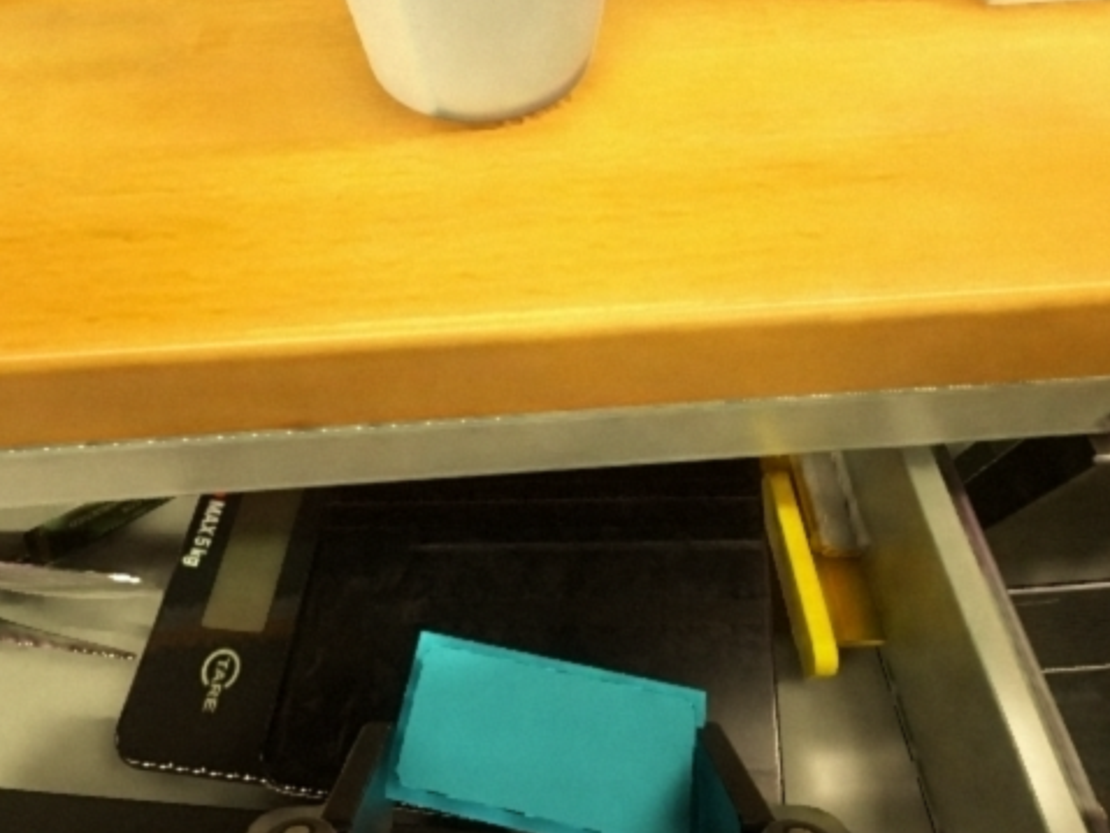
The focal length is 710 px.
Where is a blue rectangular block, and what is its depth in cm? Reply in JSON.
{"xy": [621, 790], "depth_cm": 14.0}
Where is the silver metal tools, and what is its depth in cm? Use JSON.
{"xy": [33, 576], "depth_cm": 22.9}
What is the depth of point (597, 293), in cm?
14.1
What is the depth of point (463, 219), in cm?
15.2
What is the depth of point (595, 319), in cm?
13.8
